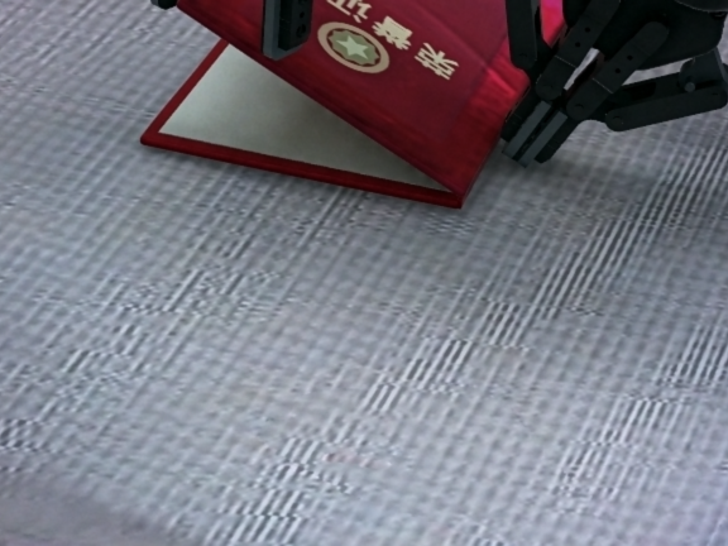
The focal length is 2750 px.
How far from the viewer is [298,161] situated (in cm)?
128.9

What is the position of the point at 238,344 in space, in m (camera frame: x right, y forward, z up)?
(-0.053, 1.160, -0.030)

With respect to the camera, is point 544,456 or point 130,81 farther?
point 130,81

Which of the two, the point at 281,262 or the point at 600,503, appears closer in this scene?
the point at 600,503

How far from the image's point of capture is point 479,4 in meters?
1.393

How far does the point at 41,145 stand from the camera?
4.258ft

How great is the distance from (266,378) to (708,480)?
18.7 centimetres

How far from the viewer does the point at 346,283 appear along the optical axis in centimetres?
120.9

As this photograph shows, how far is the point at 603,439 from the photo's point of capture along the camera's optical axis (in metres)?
1.117

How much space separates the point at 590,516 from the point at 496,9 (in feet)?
1.313

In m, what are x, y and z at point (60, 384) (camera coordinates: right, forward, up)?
(-0.124, 1.125, -0.046)

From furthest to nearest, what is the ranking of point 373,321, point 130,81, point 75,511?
point 130,81 > point 373,321 > point 75,511

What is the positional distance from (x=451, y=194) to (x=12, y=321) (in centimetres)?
22.5

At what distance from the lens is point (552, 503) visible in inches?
42.36

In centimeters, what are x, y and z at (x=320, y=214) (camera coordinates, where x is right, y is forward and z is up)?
(-2.0, 126.0, 2.7)

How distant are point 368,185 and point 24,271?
0.172 meters

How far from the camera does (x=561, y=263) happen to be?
1236 millimetres

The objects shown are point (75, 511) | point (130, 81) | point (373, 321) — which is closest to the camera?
point (75, 511)

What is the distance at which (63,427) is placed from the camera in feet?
3.605

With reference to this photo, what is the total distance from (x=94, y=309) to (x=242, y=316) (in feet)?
0.207

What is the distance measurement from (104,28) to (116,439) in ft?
1.214

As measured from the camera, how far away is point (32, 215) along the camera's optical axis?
1242 millimetres

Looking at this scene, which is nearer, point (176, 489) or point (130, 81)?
point (176, 489)
